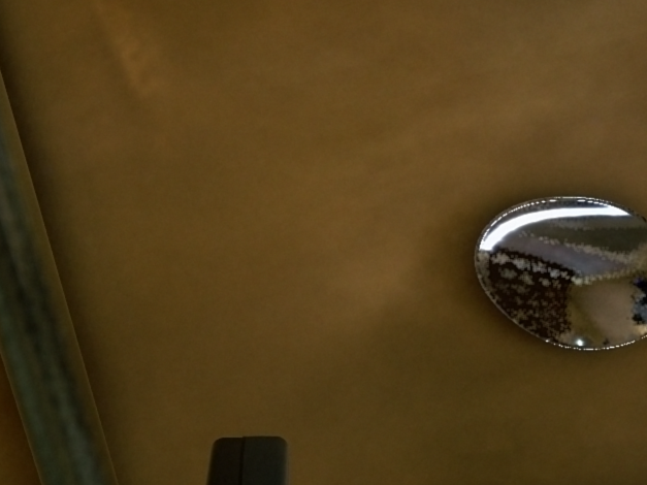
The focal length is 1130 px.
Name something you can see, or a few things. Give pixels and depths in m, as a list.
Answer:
- silver spoon (573, 256): 0.312 m

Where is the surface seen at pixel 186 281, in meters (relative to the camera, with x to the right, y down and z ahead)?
(-0.038, 0.011, 0.315)

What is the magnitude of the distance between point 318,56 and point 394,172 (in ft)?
0.124

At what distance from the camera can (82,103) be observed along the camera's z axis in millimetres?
303

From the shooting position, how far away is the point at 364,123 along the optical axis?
1.004ft

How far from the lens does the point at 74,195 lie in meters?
0.309

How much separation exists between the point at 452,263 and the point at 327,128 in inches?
2.02

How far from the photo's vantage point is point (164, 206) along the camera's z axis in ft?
1.017

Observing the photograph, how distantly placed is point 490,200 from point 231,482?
0.174m

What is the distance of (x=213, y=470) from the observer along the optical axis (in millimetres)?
158

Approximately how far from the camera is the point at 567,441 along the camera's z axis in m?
0.329

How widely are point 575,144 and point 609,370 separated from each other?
66mm

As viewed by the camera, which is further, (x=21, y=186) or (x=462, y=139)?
(x=462, y=139)

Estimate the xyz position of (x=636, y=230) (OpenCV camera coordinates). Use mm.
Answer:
(84, -3, 309)

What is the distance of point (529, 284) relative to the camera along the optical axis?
0.310m

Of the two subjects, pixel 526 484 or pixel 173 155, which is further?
pixel 526 484

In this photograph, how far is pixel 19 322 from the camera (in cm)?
28.8

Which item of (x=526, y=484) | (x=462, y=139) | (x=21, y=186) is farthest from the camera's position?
(x=526, y=484)
